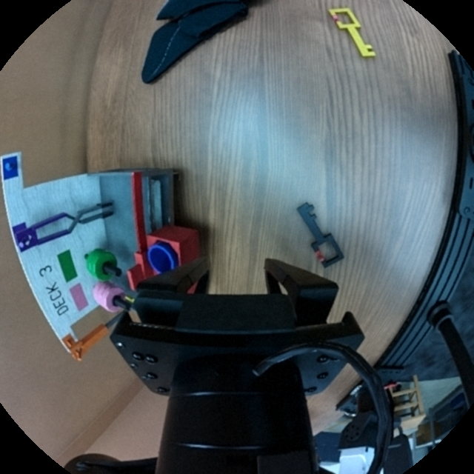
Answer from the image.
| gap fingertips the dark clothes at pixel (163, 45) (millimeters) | 380 |
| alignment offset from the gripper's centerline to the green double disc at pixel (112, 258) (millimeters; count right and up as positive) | (-190, -52) |
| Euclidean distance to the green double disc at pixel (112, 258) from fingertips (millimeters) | 215 |
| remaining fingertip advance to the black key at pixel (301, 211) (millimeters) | 98 |
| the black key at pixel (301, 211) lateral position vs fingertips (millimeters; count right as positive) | 83 |
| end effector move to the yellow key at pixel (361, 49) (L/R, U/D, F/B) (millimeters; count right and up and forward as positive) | (157, 246, 87) |
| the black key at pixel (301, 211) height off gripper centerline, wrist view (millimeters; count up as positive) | 14 |
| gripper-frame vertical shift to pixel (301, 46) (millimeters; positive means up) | 246 |
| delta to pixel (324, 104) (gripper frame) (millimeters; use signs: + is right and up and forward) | (108, 156, 107) |
